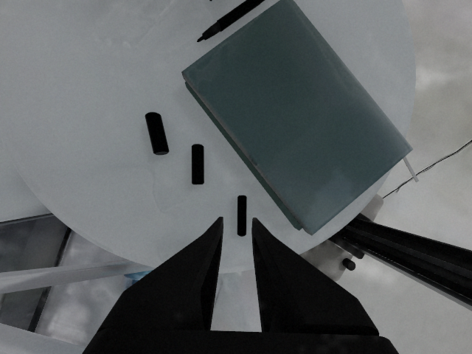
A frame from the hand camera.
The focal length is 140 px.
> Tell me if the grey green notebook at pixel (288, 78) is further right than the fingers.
Yes
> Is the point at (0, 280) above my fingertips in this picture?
No
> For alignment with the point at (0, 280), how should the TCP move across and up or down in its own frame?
Left by 39.4 centimeters, then down by 17.0 centimeters
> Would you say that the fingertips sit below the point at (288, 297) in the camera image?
No
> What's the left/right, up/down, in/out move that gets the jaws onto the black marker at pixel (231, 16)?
Left by 0.9 centimeters, then up by 18.4 centimeters, then forward by 12.4 centimeters
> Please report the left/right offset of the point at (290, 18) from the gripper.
Right by 5.6 centimeters
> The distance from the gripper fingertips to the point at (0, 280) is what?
43.2 centimeters
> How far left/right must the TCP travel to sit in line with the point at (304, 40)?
Right by 7.0 centimeters
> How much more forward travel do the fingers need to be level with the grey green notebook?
8.5 centimeters
